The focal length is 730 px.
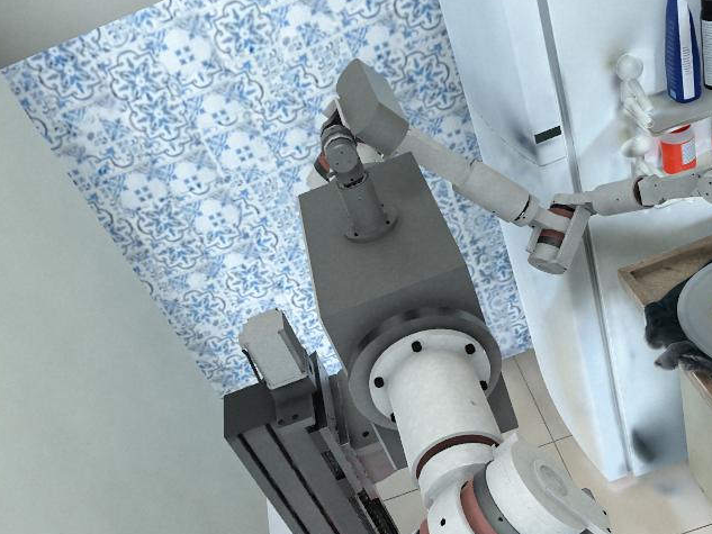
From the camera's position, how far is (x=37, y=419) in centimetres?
81.1

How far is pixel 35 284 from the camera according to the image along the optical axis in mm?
924

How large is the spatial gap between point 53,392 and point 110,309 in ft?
0.893

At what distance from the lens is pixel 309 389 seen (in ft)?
3.175

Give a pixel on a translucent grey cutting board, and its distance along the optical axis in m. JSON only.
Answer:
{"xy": [704, 326], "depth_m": 1.354}

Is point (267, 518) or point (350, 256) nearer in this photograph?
point (350, 256)

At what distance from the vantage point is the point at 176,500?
1.086 metres

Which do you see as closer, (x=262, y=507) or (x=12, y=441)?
(x=12, y=441)

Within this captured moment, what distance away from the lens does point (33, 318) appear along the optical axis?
886 millimetres

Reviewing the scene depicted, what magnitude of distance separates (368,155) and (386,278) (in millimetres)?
382

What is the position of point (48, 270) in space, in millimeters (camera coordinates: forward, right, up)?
(975, -411, -5)

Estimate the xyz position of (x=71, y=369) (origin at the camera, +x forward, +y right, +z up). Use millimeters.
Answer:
(930, -364, -131)

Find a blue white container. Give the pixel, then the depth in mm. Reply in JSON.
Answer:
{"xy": [678, 78], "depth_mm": 1309}

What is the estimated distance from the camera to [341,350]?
0.796 m

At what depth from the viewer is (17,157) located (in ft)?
3.322

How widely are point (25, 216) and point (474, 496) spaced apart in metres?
0.702

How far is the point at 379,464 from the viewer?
102.0cm

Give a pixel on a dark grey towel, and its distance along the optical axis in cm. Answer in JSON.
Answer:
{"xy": [664, 327], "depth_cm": 136.2}

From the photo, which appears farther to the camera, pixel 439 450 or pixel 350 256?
pixel 350 256

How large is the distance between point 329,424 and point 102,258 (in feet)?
1.581
